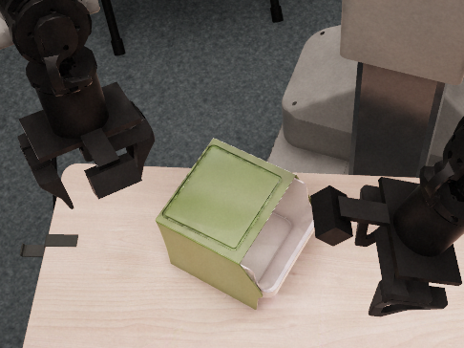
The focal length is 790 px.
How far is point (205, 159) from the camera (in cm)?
100.8
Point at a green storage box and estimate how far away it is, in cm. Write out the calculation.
Pixel: (234, 246)
Edges: (178, 186), (297, 257)
Apparent size = sqrt((297 - 178)^2 + (257 - 186)^2) = 139 px
True size ≈ 17.5 cm
Depth = focal length * true size / apparent size = 790 * 17.5 / 139 = 99.5 cm
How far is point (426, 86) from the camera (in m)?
1.07
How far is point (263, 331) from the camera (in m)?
1.03
